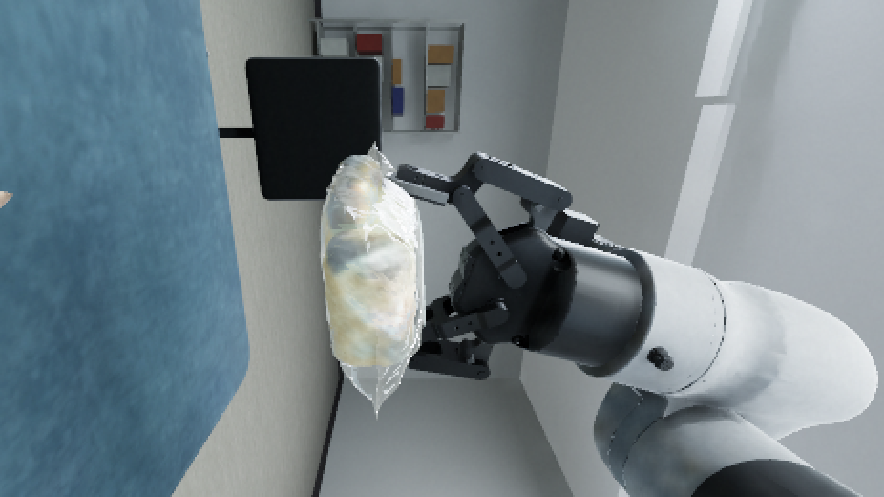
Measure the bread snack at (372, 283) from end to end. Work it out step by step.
True size ~ 15.1 cm
Edge pixels: (369, 151), (376, 418)
Size in pixels = sqrt((376 - 369)**2 + (418 - 151)**2) = 267 px
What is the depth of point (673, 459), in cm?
25.2
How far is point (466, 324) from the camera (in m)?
0.255
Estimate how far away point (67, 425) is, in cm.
34.6
